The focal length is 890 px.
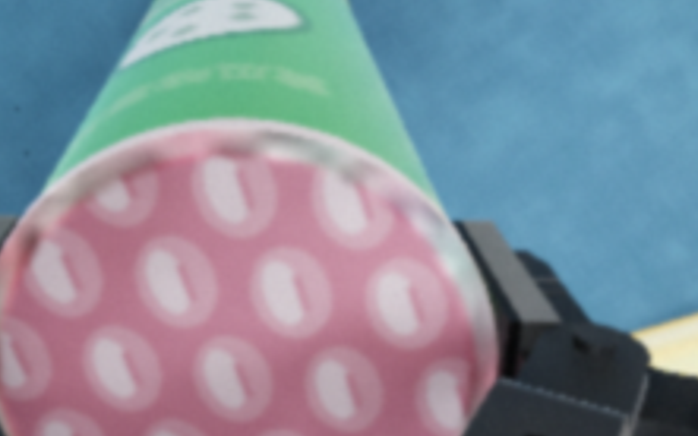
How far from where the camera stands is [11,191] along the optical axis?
341 millimetres

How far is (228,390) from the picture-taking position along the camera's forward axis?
0.395ft

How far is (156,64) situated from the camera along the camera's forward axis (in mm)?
147

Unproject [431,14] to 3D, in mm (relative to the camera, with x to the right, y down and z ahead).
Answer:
(29, -75, 333)

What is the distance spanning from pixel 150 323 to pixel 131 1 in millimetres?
230

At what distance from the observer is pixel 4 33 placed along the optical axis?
0.317 meters

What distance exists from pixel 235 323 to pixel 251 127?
2.7 cm

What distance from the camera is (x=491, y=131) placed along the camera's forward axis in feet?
1.158

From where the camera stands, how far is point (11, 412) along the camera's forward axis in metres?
0.118

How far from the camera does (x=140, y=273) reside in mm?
113

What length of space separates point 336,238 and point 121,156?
2.9 centimetres

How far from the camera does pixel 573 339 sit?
0.112 m

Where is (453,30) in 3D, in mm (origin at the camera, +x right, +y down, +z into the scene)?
(37, -70, 336)

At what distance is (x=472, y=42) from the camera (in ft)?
1.111

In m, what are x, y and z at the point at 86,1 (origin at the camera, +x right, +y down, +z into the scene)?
(-0.097, -0.080, 0.316)

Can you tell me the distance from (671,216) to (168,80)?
0.286m
